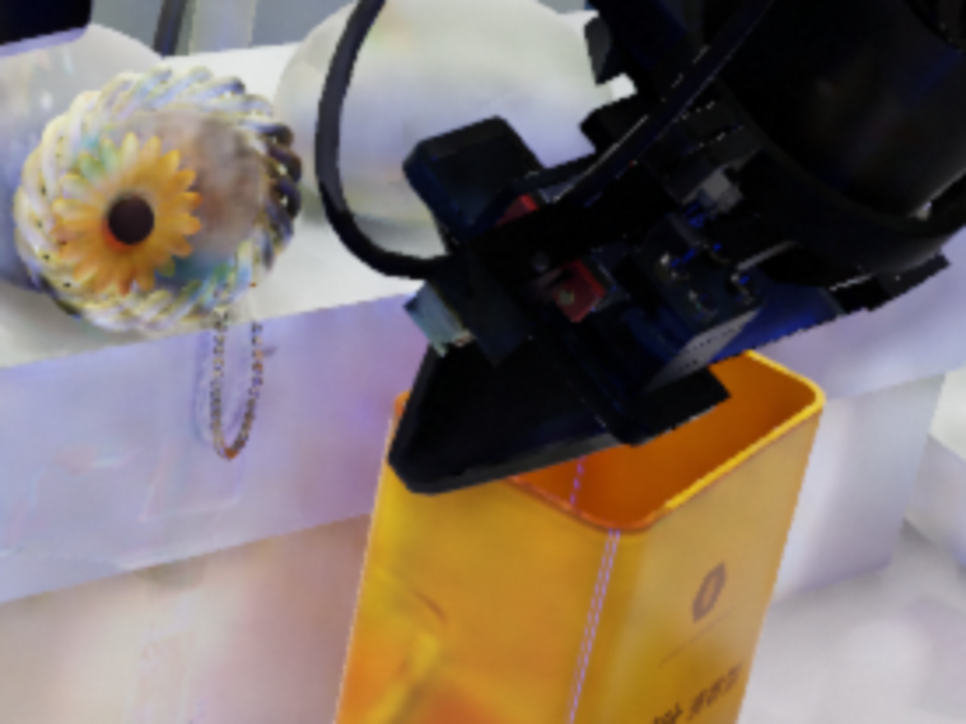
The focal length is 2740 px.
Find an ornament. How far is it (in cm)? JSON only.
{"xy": [75, 124], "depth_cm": 50.6}
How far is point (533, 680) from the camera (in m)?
0.533
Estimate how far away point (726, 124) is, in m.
0.429
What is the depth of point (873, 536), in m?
0.729
